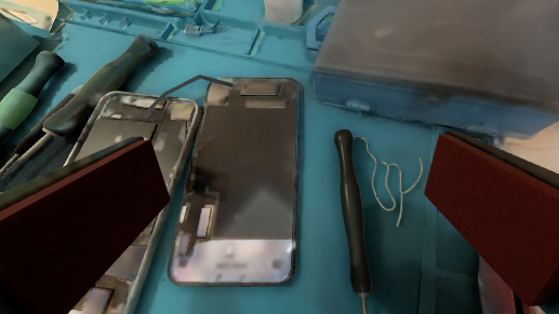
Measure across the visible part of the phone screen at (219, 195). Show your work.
True size ≈ 15.1 cm
Edge pixels: (217, 286), (222, 76)
Apparent size = √((222 - 217)² + (286 - 76)²) = 210 px
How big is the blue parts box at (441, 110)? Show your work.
True size ≈ 16.3 cm
Edge pixels: (313, 88), (545, 128)
Apparent size = √((545 - 313)² + (128 - 88)²) = 235 px
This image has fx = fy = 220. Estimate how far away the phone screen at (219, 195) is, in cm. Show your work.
Depth = focal length × true size / apparent size = 220 × 15.1 / 210 = 15.8 cm
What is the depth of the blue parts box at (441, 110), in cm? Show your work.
Depth = focal length × true size / apparent size = 220 × 16.3 / 235 = 15.3 cm
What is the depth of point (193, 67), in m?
0.193
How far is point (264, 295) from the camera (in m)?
0.132
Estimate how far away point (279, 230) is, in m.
0.141
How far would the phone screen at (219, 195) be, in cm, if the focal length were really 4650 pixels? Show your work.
Depth = focal length × true size / apparent size = 4650 × 15.1 / 210 = 334.4 cm
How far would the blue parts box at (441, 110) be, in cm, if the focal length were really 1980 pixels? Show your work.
Depth = focal length × true size / apparent size = 1980 × 16.3 / 235 = 137.3 cm
